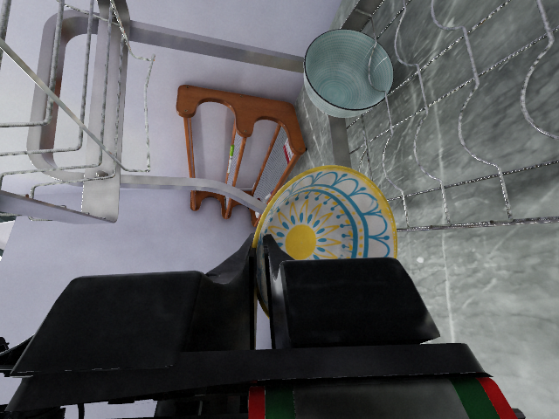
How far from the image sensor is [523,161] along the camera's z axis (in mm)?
186

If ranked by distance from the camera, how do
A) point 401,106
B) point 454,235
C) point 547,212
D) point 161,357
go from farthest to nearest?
point 401,106 > point 454,235 > point 547,212 > point 161,357

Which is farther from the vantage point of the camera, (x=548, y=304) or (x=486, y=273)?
(x=486, y=273)

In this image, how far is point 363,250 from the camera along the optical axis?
0.181m

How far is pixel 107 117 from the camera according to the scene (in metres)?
0.195

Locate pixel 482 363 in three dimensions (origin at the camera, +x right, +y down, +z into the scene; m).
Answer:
(0.198, 0.152, 0.211)

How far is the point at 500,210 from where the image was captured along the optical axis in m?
0.198

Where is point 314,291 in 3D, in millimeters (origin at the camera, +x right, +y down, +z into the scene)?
(5, 13, 31)

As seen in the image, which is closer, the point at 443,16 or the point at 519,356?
the point at 519,356

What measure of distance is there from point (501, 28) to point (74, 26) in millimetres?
436

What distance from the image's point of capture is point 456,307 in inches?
9.06

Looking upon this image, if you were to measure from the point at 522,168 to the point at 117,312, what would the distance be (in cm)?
23.2

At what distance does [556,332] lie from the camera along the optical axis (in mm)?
171

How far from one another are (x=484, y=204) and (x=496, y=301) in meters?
0.091

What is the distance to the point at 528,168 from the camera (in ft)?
0.488

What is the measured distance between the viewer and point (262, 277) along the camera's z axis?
131 millimetres

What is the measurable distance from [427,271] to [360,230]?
0.143 meters
